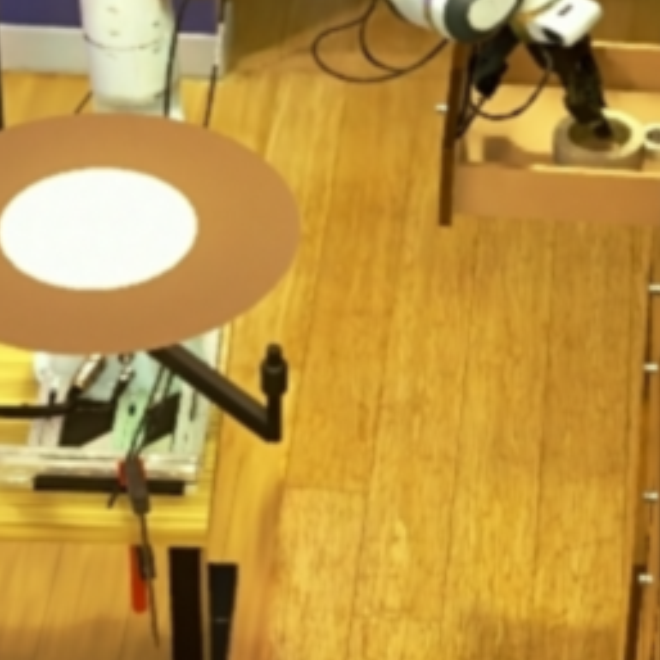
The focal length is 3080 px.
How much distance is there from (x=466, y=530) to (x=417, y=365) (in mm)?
413

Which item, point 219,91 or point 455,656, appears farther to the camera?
point 219,91

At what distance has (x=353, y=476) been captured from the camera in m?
4.973

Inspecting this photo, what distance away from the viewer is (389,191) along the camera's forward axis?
558.2cm

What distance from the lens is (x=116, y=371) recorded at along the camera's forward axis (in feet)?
12.929

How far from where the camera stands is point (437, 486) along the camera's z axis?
4955mm

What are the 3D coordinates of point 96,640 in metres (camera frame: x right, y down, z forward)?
(-0.354, 0.470, 4.676)

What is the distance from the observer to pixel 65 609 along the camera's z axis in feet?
15.509

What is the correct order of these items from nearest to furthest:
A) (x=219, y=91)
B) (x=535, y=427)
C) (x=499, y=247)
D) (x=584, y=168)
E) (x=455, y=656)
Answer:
(x=584, y=168), (x=455, y=656), (x=535, y=427), (x=499, y=247), (x=219, y=91)

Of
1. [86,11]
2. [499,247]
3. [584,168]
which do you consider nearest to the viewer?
[86,11]

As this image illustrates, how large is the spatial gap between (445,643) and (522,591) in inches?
6.54

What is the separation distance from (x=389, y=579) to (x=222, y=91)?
137.1cm

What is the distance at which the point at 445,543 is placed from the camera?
4.852 meters

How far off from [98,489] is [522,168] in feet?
2.173

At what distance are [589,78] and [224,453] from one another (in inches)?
52.20

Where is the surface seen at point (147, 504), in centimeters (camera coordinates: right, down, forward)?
(-22.0, 21.1, 373.3)

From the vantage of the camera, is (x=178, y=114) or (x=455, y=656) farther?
(x=455, y=656)

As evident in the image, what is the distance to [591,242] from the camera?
5465mm

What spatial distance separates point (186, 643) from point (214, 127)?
1.700 m

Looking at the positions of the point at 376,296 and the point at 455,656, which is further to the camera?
the point at 376,296

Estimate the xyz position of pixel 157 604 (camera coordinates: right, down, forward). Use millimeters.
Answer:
(-264, 421, 4738)

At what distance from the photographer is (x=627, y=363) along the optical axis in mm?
5202

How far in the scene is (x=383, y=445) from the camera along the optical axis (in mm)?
5033
